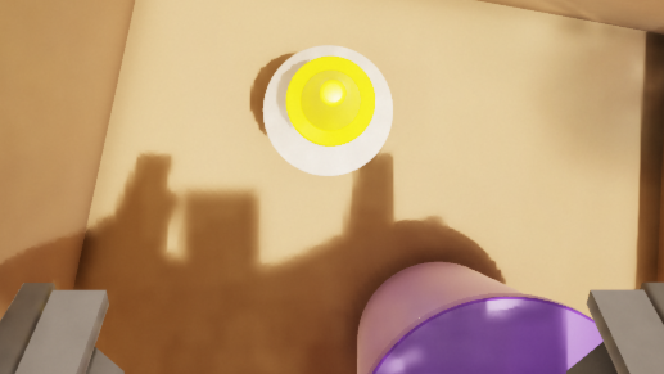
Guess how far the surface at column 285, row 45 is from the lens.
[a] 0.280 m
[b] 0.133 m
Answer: a
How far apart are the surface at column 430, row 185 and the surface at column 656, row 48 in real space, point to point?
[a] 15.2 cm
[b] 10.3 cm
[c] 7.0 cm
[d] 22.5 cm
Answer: b
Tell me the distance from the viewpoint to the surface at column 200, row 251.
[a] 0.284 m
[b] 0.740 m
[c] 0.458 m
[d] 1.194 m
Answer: a
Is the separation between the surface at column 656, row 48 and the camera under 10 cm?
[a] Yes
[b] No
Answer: b
